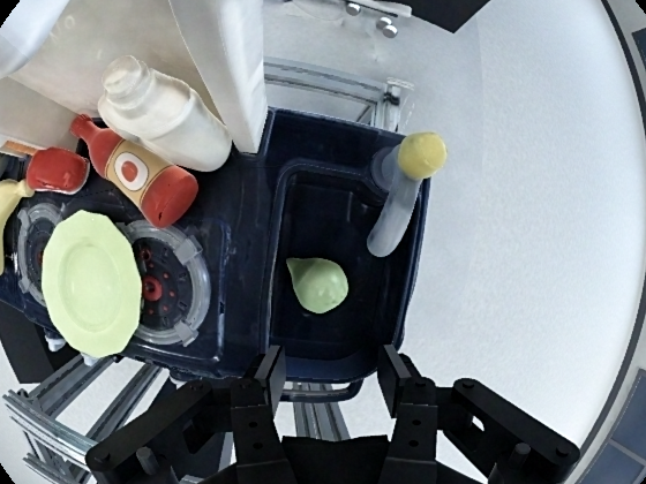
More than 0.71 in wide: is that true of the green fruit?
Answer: yes
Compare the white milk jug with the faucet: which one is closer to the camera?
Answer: the white milk jug
